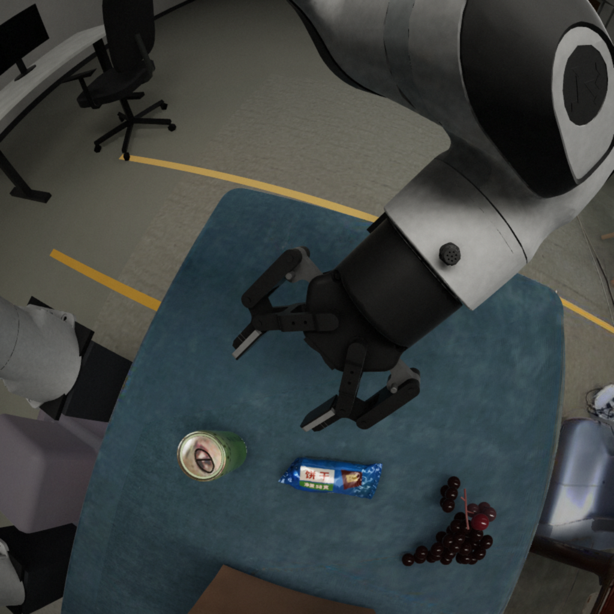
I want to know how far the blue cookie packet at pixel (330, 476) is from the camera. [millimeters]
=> 350 mm
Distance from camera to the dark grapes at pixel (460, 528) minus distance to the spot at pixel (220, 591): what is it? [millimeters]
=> 52 mm
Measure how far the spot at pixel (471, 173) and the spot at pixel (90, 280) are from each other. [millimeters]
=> 1675 mm
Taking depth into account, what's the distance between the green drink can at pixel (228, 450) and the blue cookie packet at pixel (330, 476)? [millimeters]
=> 140 mm
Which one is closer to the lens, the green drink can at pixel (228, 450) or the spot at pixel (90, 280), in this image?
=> The green drink can at pixel (228, 450)
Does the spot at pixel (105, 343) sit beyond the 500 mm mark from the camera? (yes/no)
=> Yes
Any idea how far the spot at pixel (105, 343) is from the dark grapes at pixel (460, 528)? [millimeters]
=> 1432 mm
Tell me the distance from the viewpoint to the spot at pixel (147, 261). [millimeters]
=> 1373 mm
